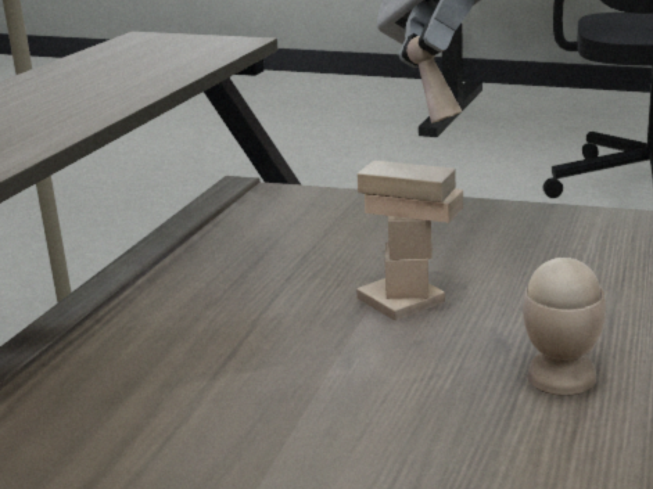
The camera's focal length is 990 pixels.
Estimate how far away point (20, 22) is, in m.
2.03
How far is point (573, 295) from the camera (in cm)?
56.1
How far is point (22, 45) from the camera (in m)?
2.04
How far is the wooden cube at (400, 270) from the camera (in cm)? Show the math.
Actual size ≈ 3.0 cm
Endpoints: (385, 270), (428, 270)
Size in pixels = 428 - 385 = 43 px
Depth = focal length × actual size / size in pixels = 990 × 3.0 / 43 = 69.1 cm
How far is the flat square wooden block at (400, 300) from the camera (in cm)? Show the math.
Actual size ≈ 5.6 cm
Endpoints: (357, 295), (435, 304)
Size in pixels = √((435 - 357)² + (304 - 295)²) = 79 px
Depth = focal length × actual size / size in pixels = 990 × 5.6 / 79 = 70.2 cm
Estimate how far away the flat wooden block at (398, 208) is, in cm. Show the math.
Actual size ≈ 6.7 cm
Endpoints: (364, 211), (462, 205)
Size in pixels = √((462 - 364)² + (211 - 205)²) = 98 px
Depth = focal length × actual size / size in pixels = 990 × 6.7 / 98 = 67.7 cm
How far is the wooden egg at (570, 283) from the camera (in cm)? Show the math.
Actual size ≈ 4.0 cm
Endpoints: (529, 283), (598, 283)
Size in pixels = 598 - 529 = 69 px
Depth = focal length × actual size / size in pixels = 990 × 4.0 / 69 = 57.4 cm
